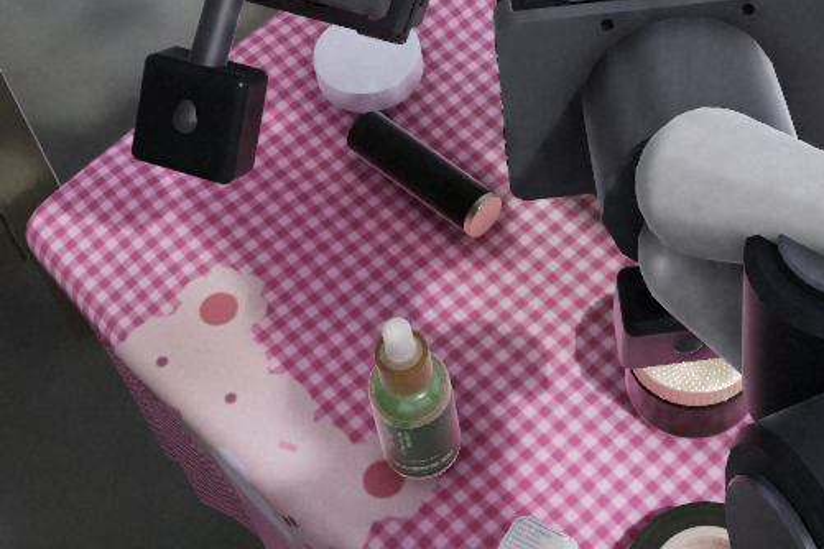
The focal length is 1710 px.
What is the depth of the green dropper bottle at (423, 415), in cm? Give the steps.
Real span ~ 3.0 cm
Endpoints: (376, 427), (455, 408)
Span in pixels = sqrt((455 - 376)**2 + (427 - 408)**2) = 81 px
Depth = focal length * real span / span in pixels = 1710 * 3.0 / 81 = 63.3 cm
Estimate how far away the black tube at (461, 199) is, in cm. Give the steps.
Real span ~ 2.8 cm
Endpoints: (441, 185), (493, 222)
Span in pixels = sqrt((493 - 441)**2 + (222 - 185)**2) = 64 px
Depth = focal length * real span / span in pixels = 1710 * 2.8 / 64 = 74.8 cm
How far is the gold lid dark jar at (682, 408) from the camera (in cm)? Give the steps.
Real span ~ 4.5 cm
Endpoints: (630, 398), (742, 420)
Span in pixels = sqrt((742 - 630)**2 + (420 - 398)**2) = 114 px
Depth = focal length * real span / span in pixels = 1710 * 4.5 / 114 = 67.5 cm
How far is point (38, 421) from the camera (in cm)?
115.7
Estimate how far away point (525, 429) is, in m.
0.68
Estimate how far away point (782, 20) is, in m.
0.48
